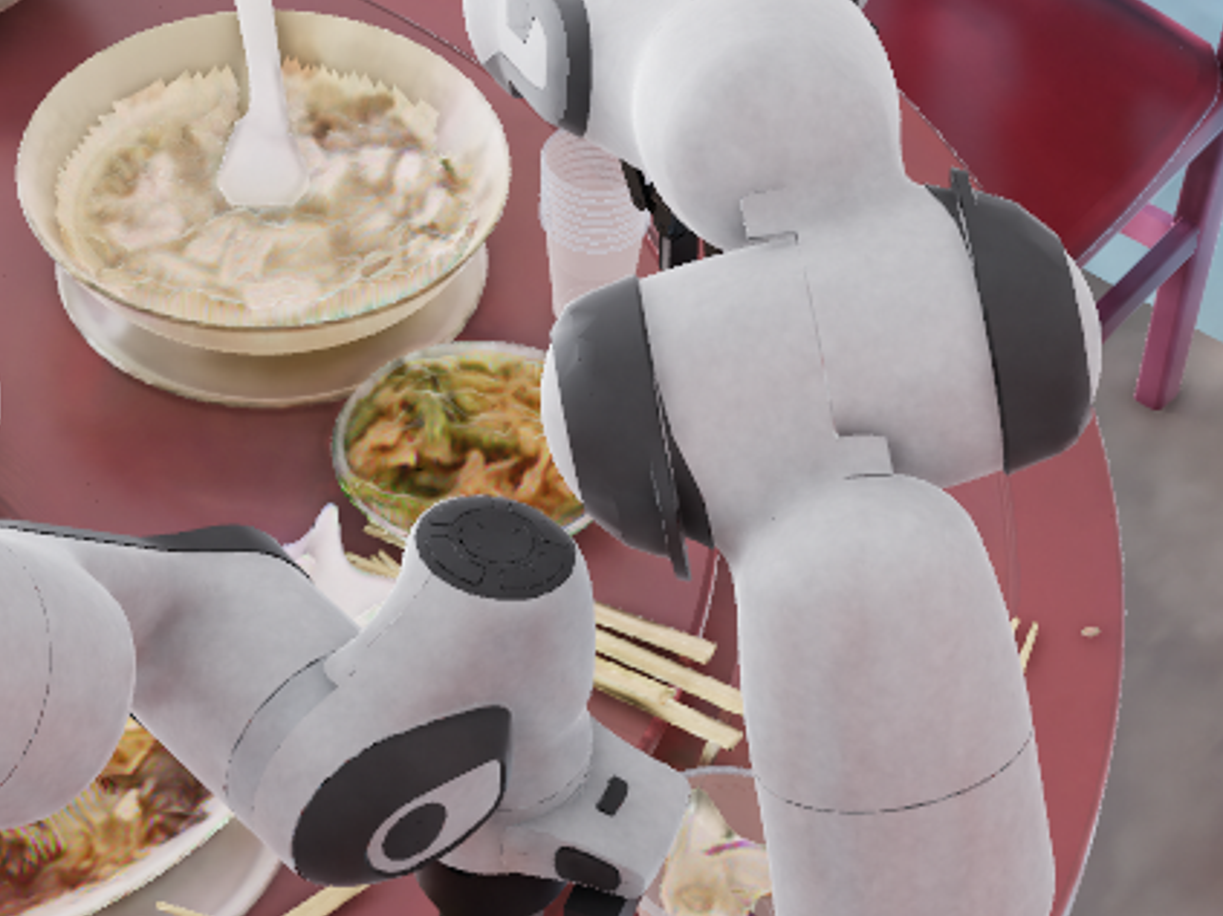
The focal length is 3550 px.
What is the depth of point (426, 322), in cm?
224.5
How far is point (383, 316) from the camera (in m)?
2.13
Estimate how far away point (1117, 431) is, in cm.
334.5
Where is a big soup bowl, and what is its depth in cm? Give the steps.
Position in the image: (342, 252)
Opposite edges: (17, 183), (508, 183)
Apparent size = 508 - 17 = 491 px
Physical size ≈ 30.2 cm
Distance = focal length * physical size / apparent size = 3550 * 30.2 / 491 = 218.4 cm
